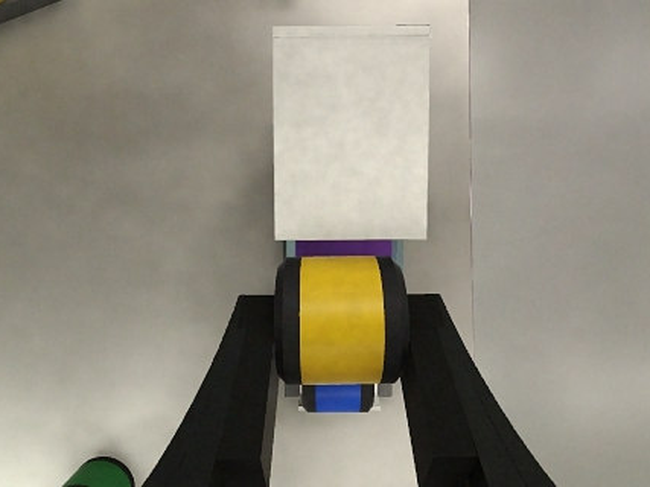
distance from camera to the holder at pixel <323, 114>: 11.9 centimeters.
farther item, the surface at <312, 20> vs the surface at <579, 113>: The surface at <579, 113>.
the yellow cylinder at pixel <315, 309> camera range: 10.8 centimeters.
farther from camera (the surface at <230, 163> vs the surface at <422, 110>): The surface at <230, 163>.
